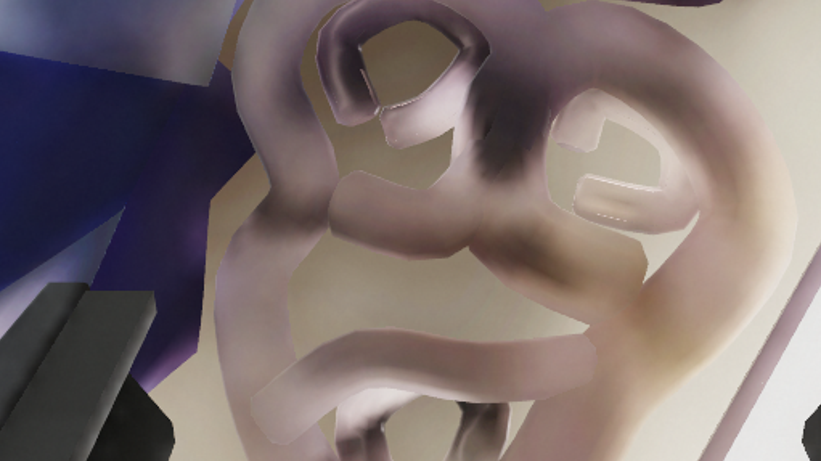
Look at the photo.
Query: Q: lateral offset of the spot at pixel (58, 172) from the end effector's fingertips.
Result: Something like 59 millimetres left.
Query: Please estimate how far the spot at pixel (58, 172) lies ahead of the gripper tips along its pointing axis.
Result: 17 millimetres.
